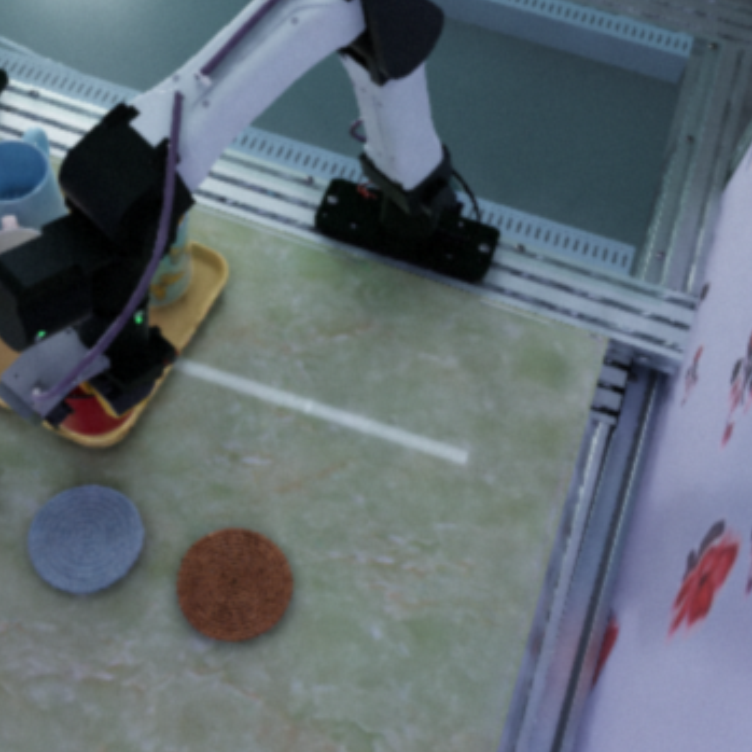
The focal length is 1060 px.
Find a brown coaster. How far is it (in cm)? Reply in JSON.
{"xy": [229, 580], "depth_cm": 97.0}
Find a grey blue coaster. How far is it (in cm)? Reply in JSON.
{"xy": [80, 535], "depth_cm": 98.5}
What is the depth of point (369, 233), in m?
1.164
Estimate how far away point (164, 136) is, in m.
0.724
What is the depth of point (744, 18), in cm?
140.7
